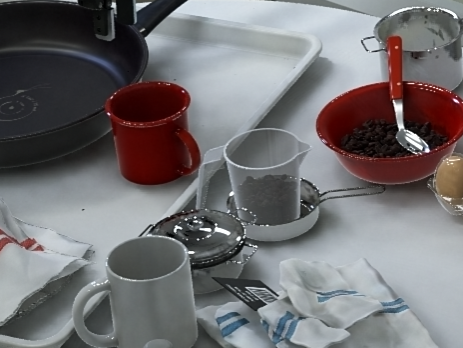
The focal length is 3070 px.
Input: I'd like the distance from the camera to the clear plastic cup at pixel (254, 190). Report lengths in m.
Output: It's roughly 3.15 m from the lens.
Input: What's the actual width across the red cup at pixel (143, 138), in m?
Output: Close to 0.08 m.
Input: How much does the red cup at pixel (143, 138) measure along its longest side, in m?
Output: 0.11 m, roughly.
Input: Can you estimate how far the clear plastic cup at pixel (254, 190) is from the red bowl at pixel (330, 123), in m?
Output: Best guess: 0.17 m.
